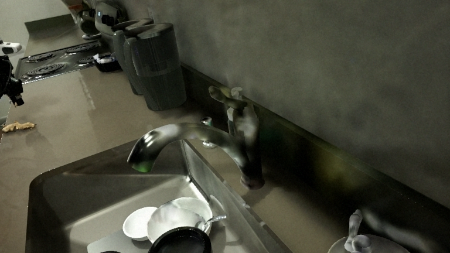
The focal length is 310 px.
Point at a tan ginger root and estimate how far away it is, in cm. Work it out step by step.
Pixel: (27, 126)
Opposite edges: (2, 128), (32, 123)
Apparent size = √((32 − 2)² + (128 − 123)²) = 30 px
Actual size ≈ 9.9 cm
Distance from the camera = focal length × actual size / apparent size = 310 × 9.9 / 30 = 102.3 cm
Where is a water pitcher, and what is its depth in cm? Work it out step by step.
Pixel: (164, 94)
Opposite edges: (148, 38), (162, 110)
Apparent size = √((162 − 148)² + (110 − 38)²) = 73 px
Actual size ≈ 23.7 cm
Distance from the camera = focal length × actual size / apparent size = 310 × 23.7 / 73 = 100.6 cm
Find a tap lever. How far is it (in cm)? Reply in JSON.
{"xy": [231, 102], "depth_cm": 54.2}
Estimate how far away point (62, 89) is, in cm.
139.6
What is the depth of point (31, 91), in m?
1.438
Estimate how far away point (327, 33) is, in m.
0.466
